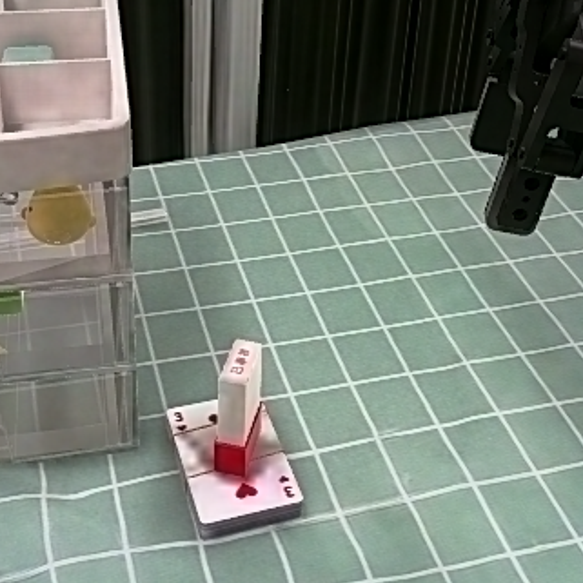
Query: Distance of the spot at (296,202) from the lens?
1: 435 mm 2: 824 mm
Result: 2
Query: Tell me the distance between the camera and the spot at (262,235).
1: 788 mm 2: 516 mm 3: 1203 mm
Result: 1
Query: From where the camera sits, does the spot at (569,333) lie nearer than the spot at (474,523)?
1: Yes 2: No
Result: 2
